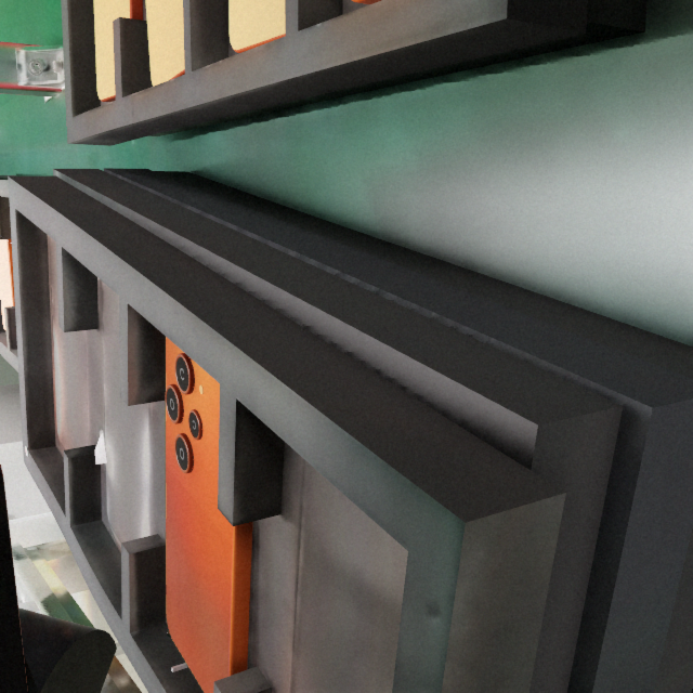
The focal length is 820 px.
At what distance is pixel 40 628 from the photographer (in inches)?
19.51

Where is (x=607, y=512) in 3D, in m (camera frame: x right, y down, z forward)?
(0.076, 0.048, 0.237)

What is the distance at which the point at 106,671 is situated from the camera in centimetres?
52.9

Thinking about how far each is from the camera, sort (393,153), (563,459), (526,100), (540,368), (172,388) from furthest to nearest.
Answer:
(393,153)
(172,388)
(526,100)
(540,368)
(563,459)

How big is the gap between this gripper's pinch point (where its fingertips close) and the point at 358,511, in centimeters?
15.3

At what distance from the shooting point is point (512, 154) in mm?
347

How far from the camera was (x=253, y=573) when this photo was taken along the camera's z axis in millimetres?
340

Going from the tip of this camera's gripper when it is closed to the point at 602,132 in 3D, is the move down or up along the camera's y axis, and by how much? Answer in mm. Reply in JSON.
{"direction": "up", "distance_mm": 109}

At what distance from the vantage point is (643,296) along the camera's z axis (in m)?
0.30

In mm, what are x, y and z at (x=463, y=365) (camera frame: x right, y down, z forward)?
(36, 6, 249)

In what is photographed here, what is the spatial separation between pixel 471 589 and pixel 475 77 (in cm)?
24.6

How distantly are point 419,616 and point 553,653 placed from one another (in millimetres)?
67

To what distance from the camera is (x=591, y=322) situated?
304 millimetres

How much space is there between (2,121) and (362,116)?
945 mm

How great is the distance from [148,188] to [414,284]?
0.26m

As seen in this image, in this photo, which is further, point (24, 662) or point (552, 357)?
point (552, 357)

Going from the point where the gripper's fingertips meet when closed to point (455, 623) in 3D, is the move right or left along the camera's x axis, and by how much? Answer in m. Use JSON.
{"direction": "right", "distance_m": 0.023}

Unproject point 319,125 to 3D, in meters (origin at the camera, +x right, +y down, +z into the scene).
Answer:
(-0.015, -0.128, 0.473)

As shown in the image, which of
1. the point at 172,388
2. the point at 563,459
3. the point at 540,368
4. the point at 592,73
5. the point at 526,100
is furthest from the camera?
the point at 172,388

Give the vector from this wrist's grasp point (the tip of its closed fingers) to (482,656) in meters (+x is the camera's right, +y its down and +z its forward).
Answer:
(0.031, 0.048, 0.093)

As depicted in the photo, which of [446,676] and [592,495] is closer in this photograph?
[446,676]

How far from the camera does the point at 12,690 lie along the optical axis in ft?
0.65

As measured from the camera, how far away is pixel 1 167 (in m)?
1.24

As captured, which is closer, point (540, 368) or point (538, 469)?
point (538, 469)

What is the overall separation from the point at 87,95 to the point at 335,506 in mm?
475

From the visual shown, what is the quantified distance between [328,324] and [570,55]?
14.2 centimetres

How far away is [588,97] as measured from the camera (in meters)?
0.31
